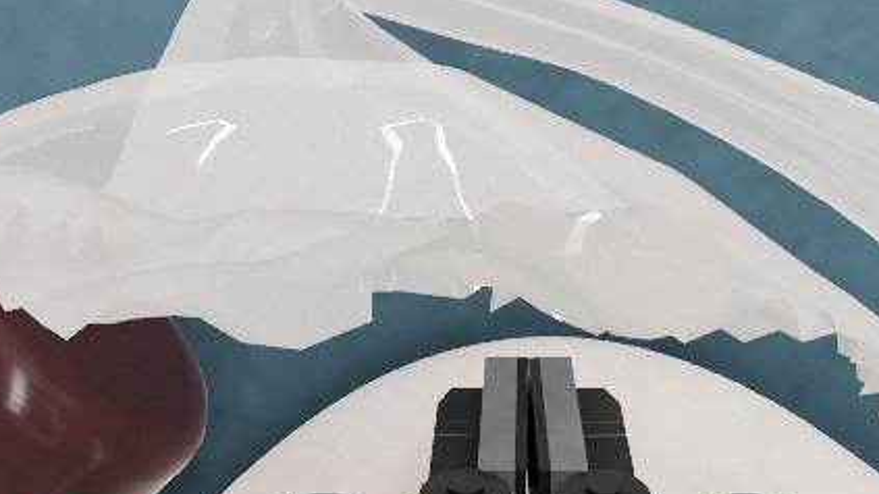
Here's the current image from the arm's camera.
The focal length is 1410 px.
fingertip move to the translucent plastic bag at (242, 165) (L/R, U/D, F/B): left by 4.5 cm, up by 3.6 cm, forward by 2.1 cm
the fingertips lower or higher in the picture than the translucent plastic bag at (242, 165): lower
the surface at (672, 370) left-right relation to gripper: right
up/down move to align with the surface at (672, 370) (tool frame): down by 1.2 cm
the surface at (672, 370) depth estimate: 26.5 cm
